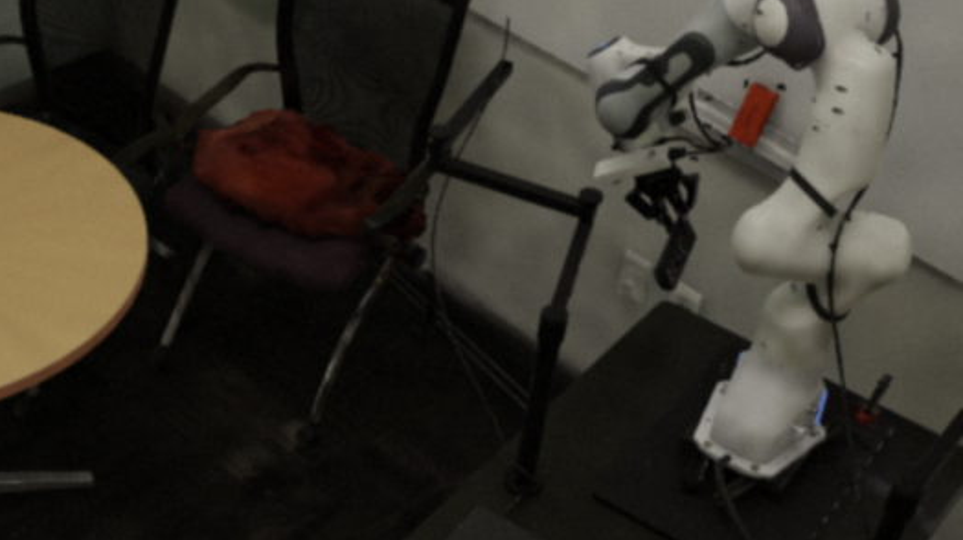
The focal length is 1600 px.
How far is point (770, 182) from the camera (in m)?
3.142
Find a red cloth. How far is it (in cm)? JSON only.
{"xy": [278, 188], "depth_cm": 351.8}
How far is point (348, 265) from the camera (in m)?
3.418
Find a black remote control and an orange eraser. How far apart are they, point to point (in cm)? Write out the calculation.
Black remote control: pixel (664, 267), depth ≈ 266.5 cm
Orange eraser: pixel (758, 98), depth ≈ 301.0 cm
Difference in the image plane ≈ 41.4 cm
Depth difference = 301.0 − 266.5 = 34.5 cm
Total distance = √(difference in the image plane² + depth difference²) = √(41.4² + 34.5²) = 53.9 cm
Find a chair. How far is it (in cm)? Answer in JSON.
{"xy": [94, 2], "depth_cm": 352.1}
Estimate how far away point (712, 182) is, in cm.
325.3
